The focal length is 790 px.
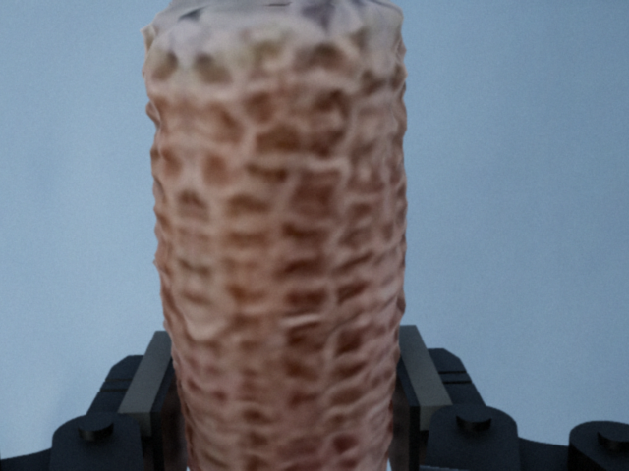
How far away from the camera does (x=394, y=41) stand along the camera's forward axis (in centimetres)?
11.2

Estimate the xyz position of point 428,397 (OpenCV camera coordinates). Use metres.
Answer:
(0.018, 0.025, 0.122)

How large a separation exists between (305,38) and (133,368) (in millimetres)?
72

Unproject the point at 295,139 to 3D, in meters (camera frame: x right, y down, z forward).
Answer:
(-0.003, -0.013, 0.106)

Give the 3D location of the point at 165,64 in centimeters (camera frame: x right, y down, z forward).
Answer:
(-2.1, -2.4, 10.9)

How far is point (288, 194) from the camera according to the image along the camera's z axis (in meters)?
0.11

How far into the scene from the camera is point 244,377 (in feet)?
0.39

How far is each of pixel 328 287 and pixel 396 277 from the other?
1.4 centimetres

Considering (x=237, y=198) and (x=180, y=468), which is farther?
(x=180, y=468)

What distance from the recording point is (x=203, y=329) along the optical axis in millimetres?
118

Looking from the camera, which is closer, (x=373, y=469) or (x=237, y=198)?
(x=237, y=198)

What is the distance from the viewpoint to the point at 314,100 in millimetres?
105

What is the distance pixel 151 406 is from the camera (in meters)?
0.12

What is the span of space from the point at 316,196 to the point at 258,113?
0.046 ft

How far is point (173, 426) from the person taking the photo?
13.0cm

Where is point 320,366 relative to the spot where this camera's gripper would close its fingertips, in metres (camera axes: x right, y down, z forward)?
(0.006, -0.009, -0.034)

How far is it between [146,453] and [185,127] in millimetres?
48

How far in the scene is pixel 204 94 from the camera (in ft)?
0.35

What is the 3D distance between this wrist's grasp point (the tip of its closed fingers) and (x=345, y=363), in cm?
3.5

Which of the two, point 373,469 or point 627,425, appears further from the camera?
point 373,469

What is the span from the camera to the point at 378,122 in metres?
0.11

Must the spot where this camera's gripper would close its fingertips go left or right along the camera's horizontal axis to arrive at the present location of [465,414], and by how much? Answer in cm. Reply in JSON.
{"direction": "right", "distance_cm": 2.7}

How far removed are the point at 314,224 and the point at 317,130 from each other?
1.3cm
